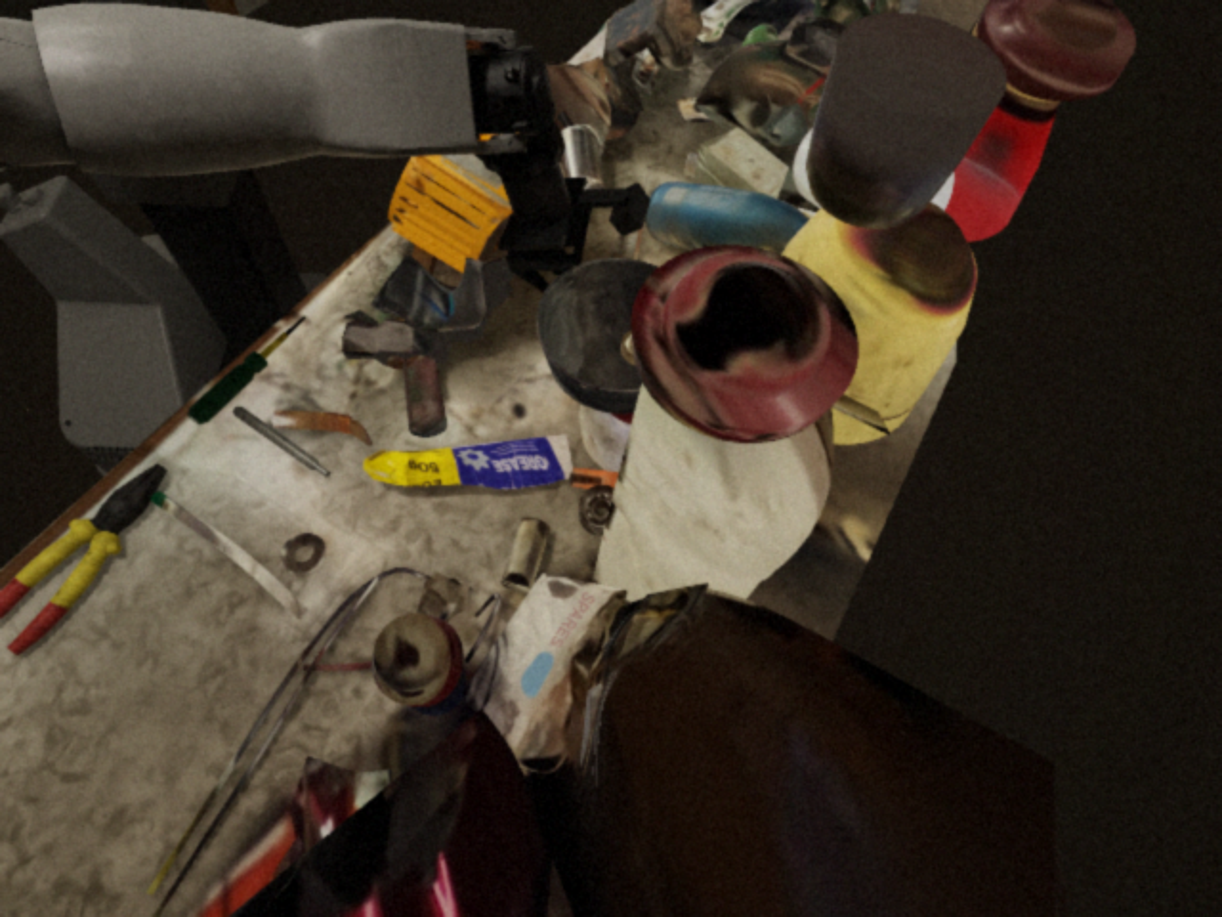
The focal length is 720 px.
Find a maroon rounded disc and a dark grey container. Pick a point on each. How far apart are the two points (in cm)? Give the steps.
Maroon rounded disc: at (736, 337), depth ~ 47.8 cm
Dark grey container: at (869, 104), depth ~ 49.6 cm
Gap across the image ~ 18.8 cm
Depth gap = 49.6 - 47.8 = 1.8 cm
Total distance = sqrt(gap across the image**2 + depth gap**2) = sqrt(18.8**2 + 1.8**2) = 18.9 cm
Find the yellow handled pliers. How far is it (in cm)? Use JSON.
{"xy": [119, 516], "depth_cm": 71.4}
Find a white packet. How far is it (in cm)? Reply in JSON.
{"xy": [539, 661], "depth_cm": 63.5}
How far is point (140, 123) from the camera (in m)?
0.47
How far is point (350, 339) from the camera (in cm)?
81.7
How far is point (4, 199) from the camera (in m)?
1.04
